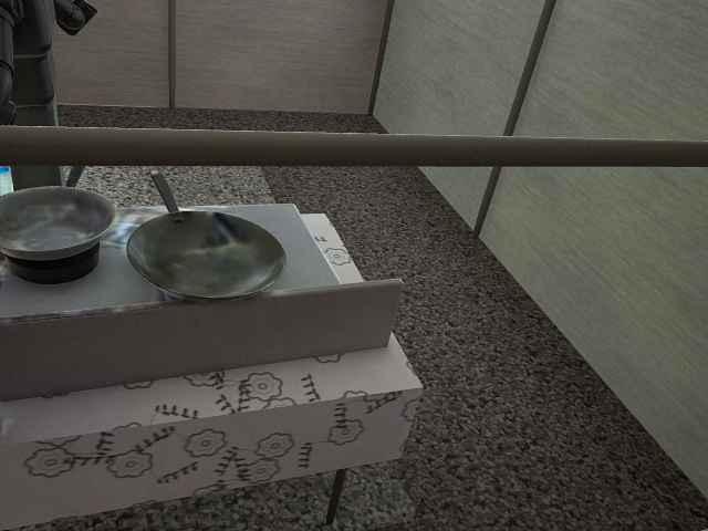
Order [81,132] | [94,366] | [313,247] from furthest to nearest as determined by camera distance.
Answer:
[313,247], [94,366], [81,132]

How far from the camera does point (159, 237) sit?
4.229 ft

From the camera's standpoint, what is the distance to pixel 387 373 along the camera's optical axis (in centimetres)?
132.3

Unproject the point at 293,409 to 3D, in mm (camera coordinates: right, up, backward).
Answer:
(-117, -281, -1215)

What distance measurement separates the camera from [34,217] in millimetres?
1311

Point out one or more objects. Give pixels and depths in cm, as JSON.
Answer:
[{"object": "floral tablecloth", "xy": [156, 460], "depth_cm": 117.3}, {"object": "grey wok", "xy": [245, 252], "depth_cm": 133.6}]

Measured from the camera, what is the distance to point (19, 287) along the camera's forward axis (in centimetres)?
120.3

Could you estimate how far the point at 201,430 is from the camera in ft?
3.82

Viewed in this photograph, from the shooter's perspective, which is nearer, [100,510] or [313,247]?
[100,510]

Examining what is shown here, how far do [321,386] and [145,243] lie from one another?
455mm

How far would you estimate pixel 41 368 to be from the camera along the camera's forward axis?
109.1cm

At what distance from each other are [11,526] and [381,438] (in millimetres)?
729

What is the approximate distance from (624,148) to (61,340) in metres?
0.97

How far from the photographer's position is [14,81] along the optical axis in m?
1.73

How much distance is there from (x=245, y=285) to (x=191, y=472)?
381 millimetres

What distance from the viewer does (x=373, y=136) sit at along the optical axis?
808mm

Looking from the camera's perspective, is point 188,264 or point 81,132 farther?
point 188,264

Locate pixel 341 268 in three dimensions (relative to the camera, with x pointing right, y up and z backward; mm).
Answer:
(-33, -7, -1618)
